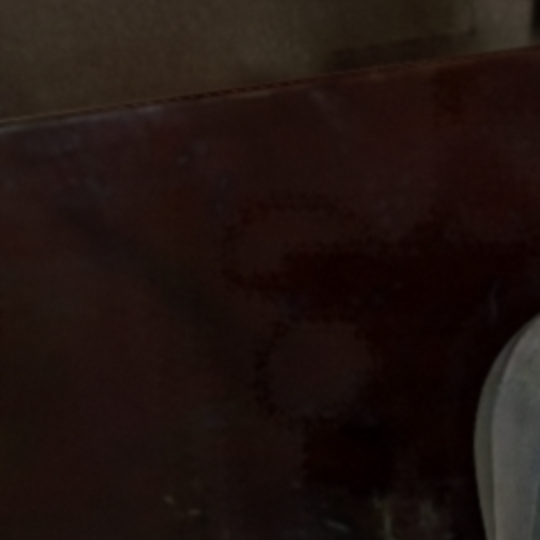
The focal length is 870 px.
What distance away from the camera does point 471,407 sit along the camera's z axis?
23.3 cm

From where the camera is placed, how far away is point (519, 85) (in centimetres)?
23.4

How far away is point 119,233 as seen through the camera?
0.244m

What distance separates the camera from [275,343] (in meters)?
0.239

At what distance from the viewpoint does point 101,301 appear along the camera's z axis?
24.5 centimetres

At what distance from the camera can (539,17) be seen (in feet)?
3.250

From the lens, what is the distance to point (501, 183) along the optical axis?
9.20 inches

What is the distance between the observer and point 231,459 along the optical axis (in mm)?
240

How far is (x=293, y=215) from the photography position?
0.786ft
